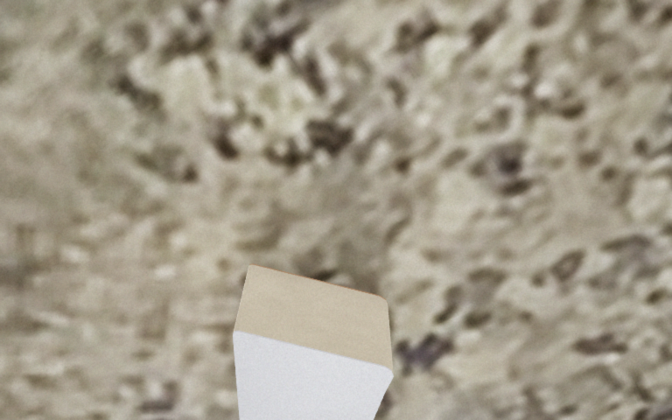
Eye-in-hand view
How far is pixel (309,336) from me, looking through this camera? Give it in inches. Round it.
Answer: approx. 4 in
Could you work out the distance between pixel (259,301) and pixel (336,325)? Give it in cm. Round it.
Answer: approx. 1 cm
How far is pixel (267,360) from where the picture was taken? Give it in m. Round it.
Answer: approx. 0.11 m
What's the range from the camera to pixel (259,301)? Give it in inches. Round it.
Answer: approx. 4 in
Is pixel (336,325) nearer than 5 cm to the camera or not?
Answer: no
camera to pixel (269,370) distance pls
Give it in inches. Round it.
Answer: approx. 4 in
